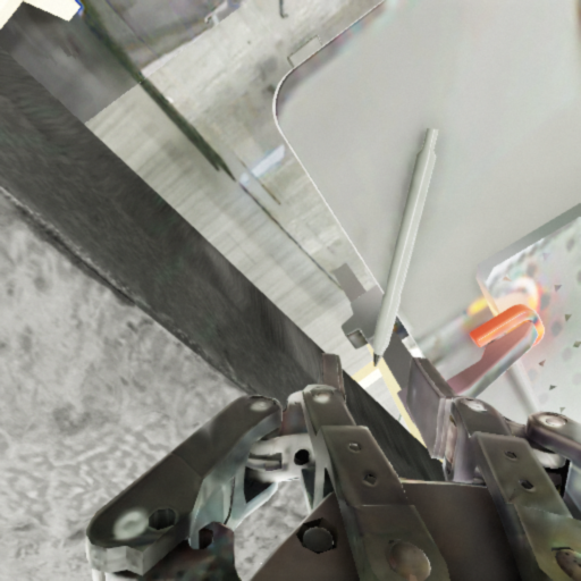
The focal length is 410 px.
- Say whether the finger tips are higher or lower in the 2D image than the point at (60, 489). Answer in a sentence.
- In the 2D image, the finger tips appear higher than the point at (60, 489).
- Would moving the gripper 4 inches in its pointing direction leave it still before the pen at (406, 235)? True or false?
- False
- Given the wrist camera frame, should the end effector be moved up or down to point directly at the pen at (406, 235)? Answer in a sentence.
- In this camera frame, the fingers aim at the pen at (406, 235) once they move up.
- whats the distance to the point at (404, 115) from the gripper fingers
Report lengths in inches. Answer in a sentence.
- The gap from the gripper tips to the point at (404, 115) is around 5.4 inches.
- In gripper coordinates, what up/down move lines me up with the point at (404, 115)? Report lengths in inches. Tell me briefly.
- Shift 4.6 inches up.
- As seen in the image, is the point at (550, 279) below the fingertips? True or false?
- False.
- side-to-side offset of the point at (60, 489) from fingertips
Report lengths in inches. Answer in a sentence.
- The horizontal offset in the image from the tool tip to the point at (60, 489) is 6.5 inches to the left.
